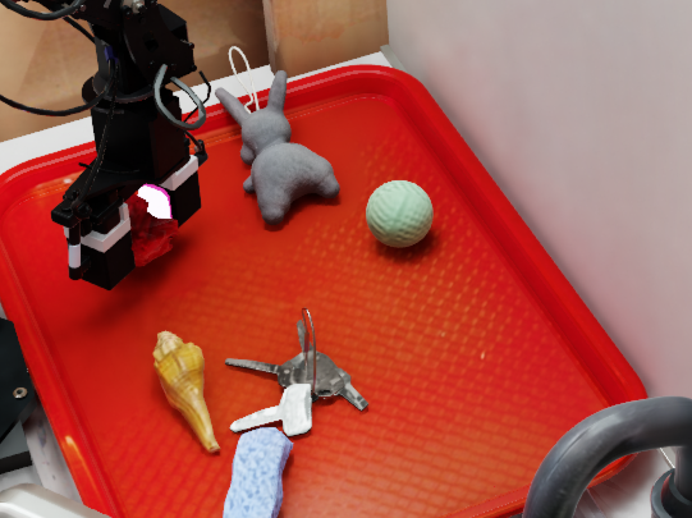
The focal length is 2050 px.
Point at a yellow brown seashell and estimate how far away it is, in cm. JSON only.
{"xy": [189, 361], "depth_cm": 116.8}
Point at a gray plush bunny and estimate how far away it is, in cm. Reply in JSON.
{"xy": [306, 173], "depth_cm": 129.2}
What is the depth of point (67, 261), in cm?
127.8
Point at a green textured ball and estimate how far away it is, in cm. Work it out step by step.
Position in the image: (401, 224)
Endpoints: (375, 237), (423, 190)
Apparent size = √((423 − 375)² + (237 − 190)²) = 67 px
True size ≈ 4.1 cm
Distance = focal length × true size ÷ apparent size = 2050 × 4.1 ÷ 67 = 125.4 cm
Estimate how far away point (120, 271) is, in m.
1.212
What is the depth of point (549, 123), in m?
1.173
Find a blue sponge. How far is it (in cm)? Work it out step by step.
Position in the image: (266, 470)
Endpoints: (232, 469), (281, 478)
Apparent size = √((281 − 232)² + (478 − 469)²) = 50 px
True size ≈ 2.7 cm
Distance = focal length × true size ÷ apparent size = 2050 × 2.7 ÷ 50 = 110.7 cm
